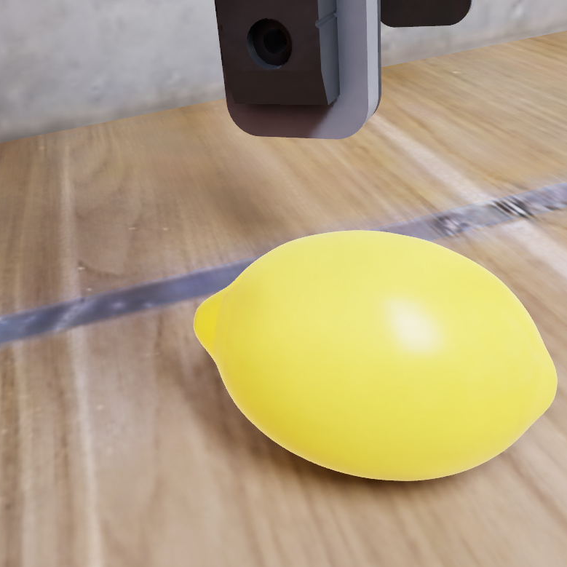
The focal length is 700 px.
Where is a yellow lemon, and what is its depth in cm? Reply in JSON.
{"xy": [322, 356], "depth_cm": 14.4}
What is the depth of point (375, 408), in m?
0.14
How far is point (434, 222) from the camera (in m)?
0.28
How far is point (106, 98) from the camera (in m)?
0.44
